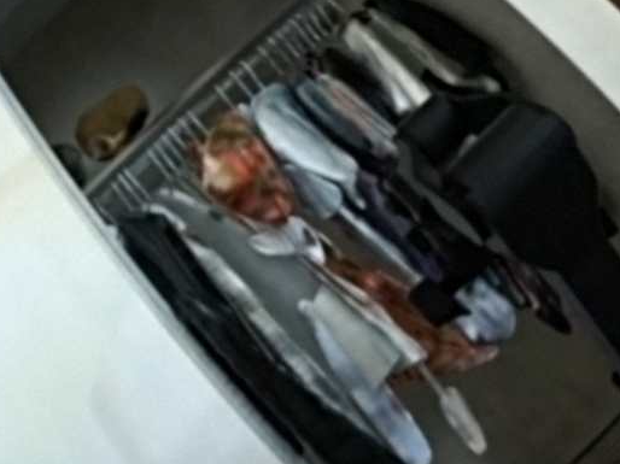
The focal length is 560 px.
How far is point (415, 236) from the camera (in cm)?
68.5
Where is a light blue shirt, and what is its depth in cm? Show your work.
Position in the image: (308, 142)
Edges: (297, 197), (350, 157)
Span in the image = sqrt((350 - 297)^2 + (197 - 157)^2) = 66 px
Physical span ≈ 11.2 cm
Distance from the camera = focal length * physical span / span in the image = 560 * 11.2 / 66 = 95.0 cm
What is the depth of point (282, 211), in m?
0.922
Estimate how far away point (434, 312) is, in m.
0.642
